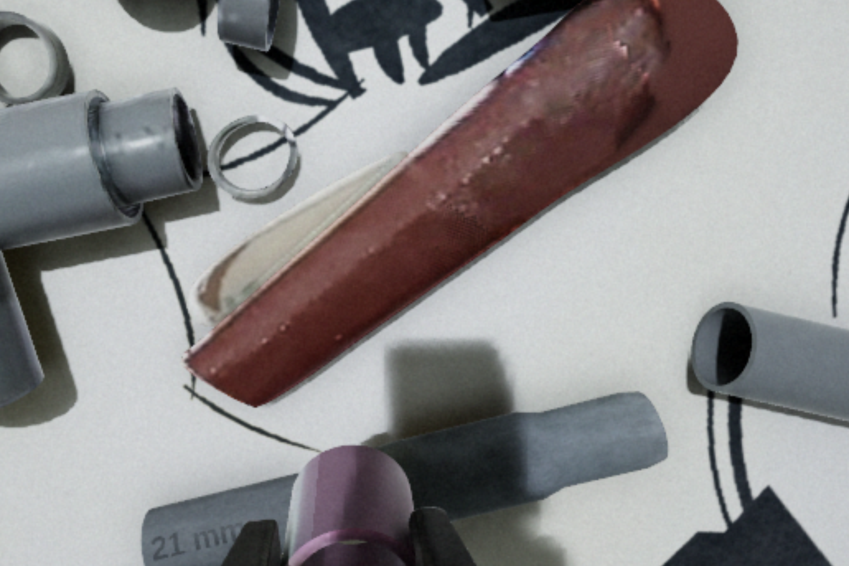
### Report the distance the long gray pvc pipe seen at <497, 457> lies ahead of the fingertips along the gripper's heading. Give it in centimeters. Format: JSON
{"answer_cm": 5.9}

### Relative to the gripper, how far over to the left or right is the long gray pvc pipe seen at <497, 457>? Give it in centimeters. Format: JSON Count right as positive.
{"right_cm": 4.3}

